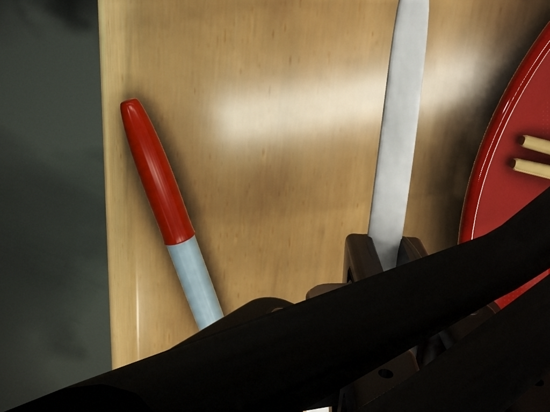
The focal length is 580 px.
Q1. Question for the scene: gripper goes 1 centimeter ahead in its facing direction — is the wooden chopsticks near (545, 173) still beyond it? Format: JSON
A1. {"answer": true}

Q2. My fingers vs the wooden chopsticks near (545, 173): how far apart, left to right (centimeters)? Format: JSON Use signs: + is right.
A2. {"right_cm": 5.6}

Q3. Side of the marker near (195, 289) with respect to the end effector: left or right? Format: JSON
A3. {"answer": "left"}

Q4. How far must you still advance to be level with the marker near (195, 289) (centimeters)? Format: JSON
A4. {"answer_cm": 4.3}

